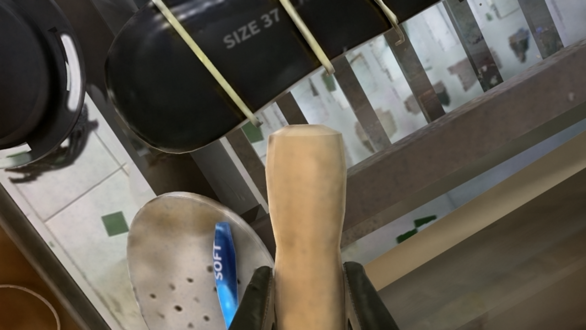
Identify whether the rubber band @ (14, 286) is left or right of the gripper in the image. left
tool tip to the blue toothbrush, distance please 7.8 centimetres
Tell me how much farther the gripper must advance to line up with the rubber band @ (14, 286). 5.0 centimetres
